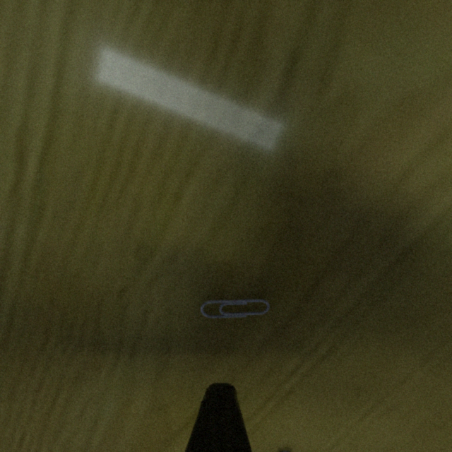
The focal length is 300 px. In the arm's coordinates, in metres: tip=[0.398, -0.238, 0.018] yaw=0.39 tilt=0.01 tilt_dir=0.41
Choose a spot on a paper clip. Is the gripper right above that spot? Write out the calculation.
Paper clip: pixel (239, 301)
Going straight down, the gripper lands at: (221, 311)
Gap right in the picture ≈ 0.008 m
Gap up in the picture ≈ 0.008 m
Picture right, in the arm's axes = (cos(yaw), sin(yaw)) = (cos(0.39), sin(0.39)) = (0.925, 0.380)
Picture up, in the arm's axes = (-sin(yaw), cos(yaw)) = (-0.380, 0.925)
Move = gap right · picture right + gap up · picture up = 0.008 · (0.925, 0.380) + 0.008 · (-0.380, 0.925) = (0.004, 0.010) m
New position = tip + move = (0.398, -0.238) + (0.004, 0.010) = (0.402, -0.228) m
Length of the move = √(0.004² + 0.010²) = 0.011 m
Lined up (within 0.02 m)? 0.011 < 0.02, so yes
